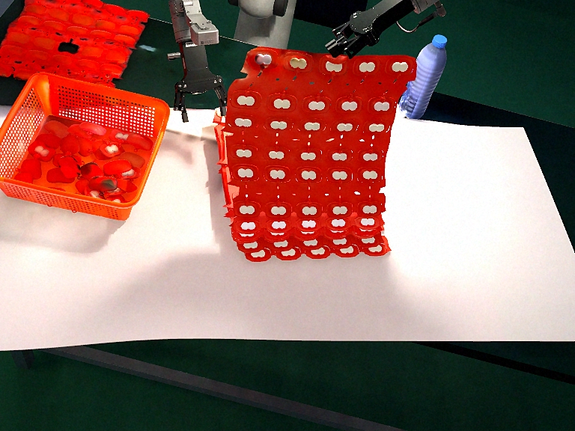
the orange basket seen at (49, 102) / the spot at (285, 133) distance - 0.54 m
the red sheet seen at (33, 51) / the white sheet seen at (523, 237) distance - 1.17 m
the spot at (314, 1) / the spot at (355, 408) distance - 1.34 m
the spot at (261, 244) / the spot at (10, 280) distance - 0.45 m
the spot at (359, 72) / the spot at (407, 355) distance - 1.24 m
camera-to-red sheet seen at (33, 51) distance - 1.51 m
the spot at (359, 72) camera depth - 1.08 m
